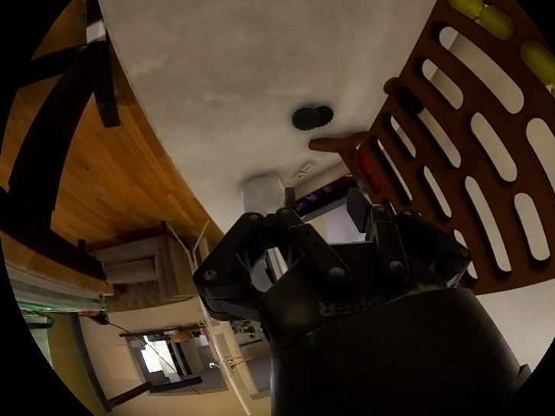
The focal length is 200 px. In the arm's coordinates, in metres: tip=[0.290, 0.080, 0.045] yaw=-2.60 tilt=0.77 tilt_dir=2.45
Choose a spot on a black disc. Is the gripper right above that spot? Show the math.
Black disc: pixel (305, 116)
Going straight down, the gripper lands at: (281, 112)
Error right in the picture ≈ 0.026 m
Error up in the picture ≈ -0.005 m
Picture right, in the arm's axes = (cos(yaw), sin(yaw)) = (cos(-2.60), sin(-2.60)) = (-0.857, -0.516)
Picture up, in the arm's axes = (-sin(yaw), cos(yaw)) = (0.516, -0.857)
Move = error right × picture right + error up × picture up = 0.026 × (-0.857, -0.516) + (-0.005) × (0.516, -0.857) = (-0.025, -0.009) m
Goal = tip + move = (0.290, 0.080) + (-0.025, -0.009) = (0.265, 0.071) m
Length of the move = √((-0.025)² + (-0.009)²) = 0.027 m
Lined up (within 0.02 m)? 0.027 ≥ 0.02, so no
